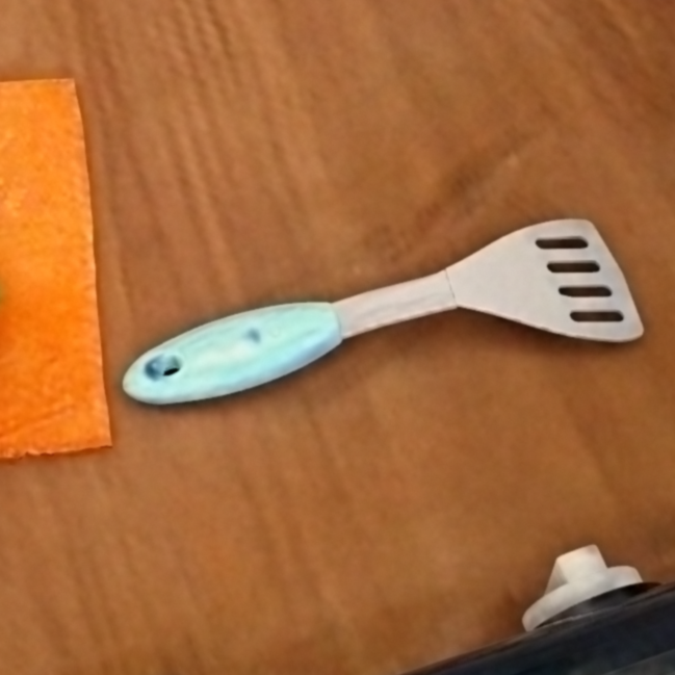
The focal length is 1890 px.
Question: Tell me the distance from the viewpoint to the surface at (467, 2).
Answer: Roughly 519 millimeters from the viewpoint.

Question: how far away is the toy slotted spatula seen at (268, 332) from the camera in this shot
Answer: 452 millimeters, roughly.

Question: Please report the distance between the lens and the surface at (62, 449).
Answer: I'd say 446 millimeters.

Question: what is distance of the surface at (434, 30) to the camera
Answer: 514 millimeters, roughly.

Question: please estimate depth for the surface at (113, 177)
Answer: About 486 millimeters from the camera.

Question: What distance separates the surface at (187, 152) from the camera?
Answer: Maybe 491 millimeters.

